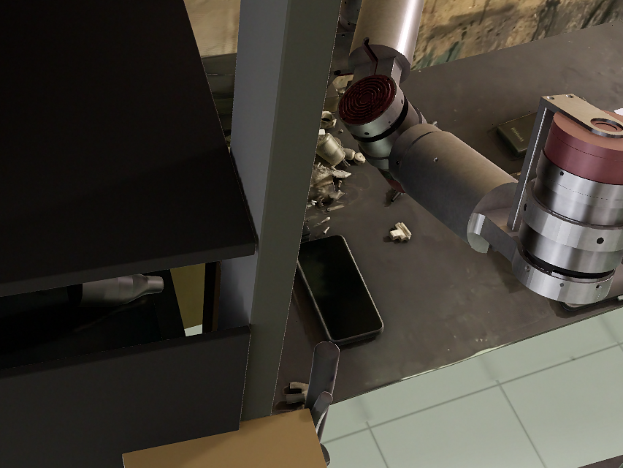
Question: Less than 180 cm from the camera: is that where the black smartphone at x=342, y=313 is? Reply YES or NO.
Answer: YES

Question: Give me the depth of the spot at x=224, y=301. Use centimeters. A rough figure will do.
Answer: 122 cm

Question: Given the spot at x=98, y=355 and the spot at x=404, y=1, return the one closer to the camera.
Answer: The spot at x=98, y=355

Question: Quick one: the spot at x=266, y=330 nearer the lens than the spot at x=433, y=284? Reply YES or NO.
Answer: YES

